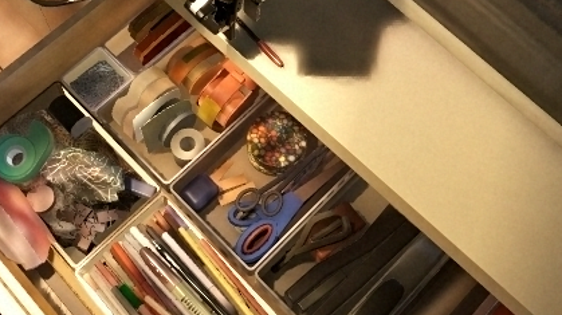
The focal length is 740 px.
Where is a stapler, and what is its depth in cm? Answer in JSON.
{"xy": [392, 292], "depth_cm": 85.8}
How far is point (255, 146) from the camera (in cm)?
98.3
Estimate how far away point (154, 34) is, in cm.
105.2
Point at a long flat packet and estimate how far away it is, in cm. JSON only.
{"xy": [26, 227], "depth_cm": 92.4}
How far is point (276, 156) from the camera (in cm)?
97.6
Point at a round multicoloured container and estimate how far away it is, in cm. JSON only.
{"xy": [271, 140], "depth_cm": 98.7}
